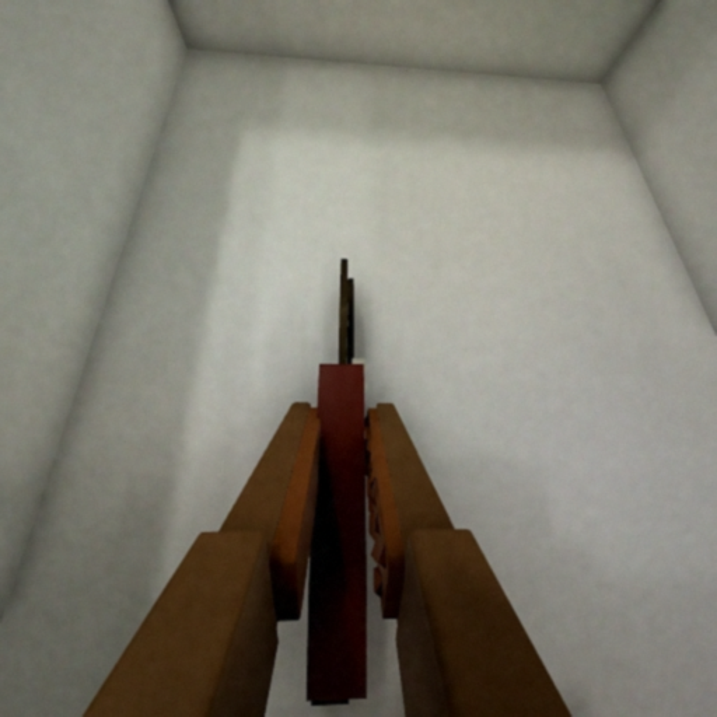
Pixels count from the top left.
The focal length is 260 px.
By my estimate, the thread snips at pixel (340, 623) are 0.047 metres from the camera.
From the lens, the surface at (492, 475) is about 0.077 metres away.
The distance between the lens and the surface at (357, 616) is 0.047 metres.
The surface at (216, 462) sits 0.073 metres from the camera.
The camera sees the surface at (193, 7) at a depth of 0.116 metres.
The direct distance between the surface at (357, 616) and the thread snips at pixel (340, 623) works out to 0.003 metres.
From where the picture was taken, the surface at (398, 290) is about 0.094 metres away.
